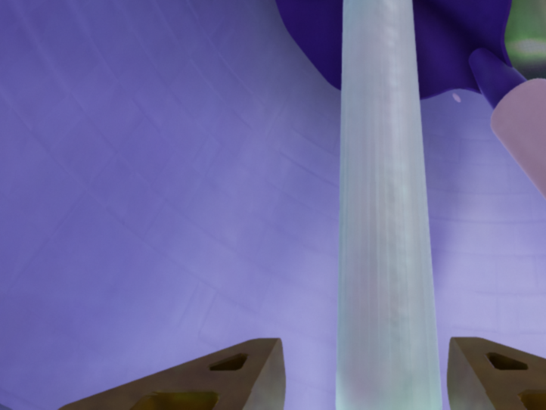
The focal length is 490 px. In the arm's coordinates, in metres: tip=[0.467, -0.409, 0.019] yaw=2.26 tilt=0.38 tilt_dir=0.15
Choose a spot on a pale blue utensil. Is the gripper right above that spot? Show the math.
Pale blue utensil: pixel (392, 340)
Going straight down, the gripper lands at: (373, 299)
Offset right in the picture ~ 0.005 m
Offset up in the picture ~ -0.005 m
Picture right, in the arm's axes = (cos(yaw), sin(yaw)) = (cos(2.26), sin(2.26)) = (-0.636, 0.772)
Picture up, in the arm's axes = (-sin(yaw), cos(yaw)) = (-0.772, -0.636)
Move = offset right * picture right + offset up * picture up = 0.005 * (-0.636, 0.772) + (-0.005) * (-0.772, -0.636) = (0.001, 0.007) m
New position = tip + move = (0.467, -0.409) + (0.001, 0.007) = (0.468, -0.402) m
Length of the move = sqrt(0.001**2 + 0.007**2) = 0.007 m
Lined up (within 0.02 m)? 0.007 < 0.02, so yes
